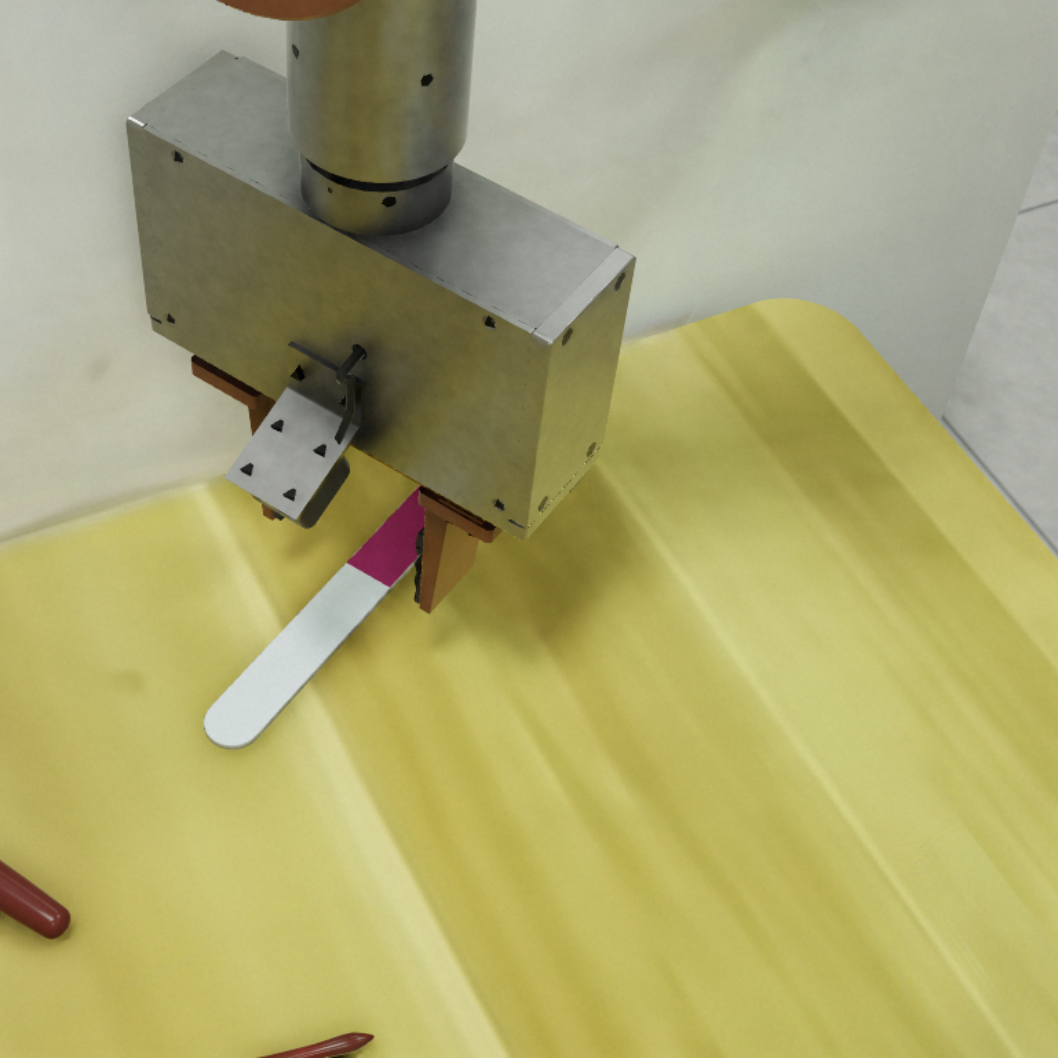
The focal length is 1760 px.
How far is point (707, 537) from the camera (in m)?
0.669
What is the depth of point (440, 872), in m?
0.569
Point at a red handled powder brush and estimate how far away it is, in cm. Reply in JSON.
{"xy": [28, 914], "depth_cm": 53.5}
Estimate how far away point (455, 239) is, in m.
0.476
